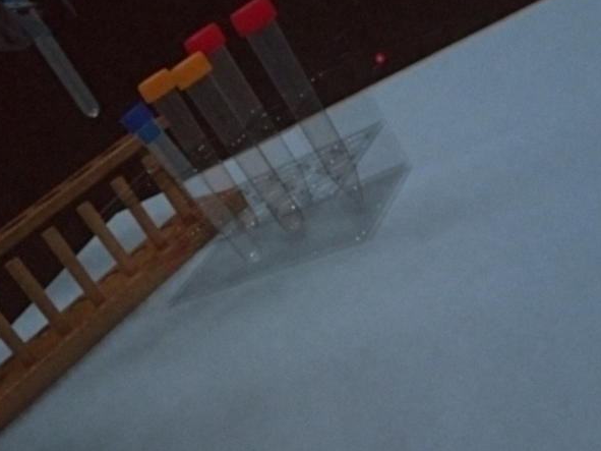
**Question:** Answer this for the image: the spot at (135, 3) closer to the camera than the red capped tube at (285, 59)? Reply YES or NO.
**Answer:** NO

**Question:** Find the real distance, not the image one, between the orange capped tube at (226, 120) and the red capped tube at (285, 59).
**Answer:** around 53 millimetres

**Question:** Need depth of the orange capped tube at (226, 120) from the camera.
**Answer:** around 429 millimetres

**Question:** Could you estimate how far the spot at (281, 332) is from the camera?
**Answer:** around 364 millimetres

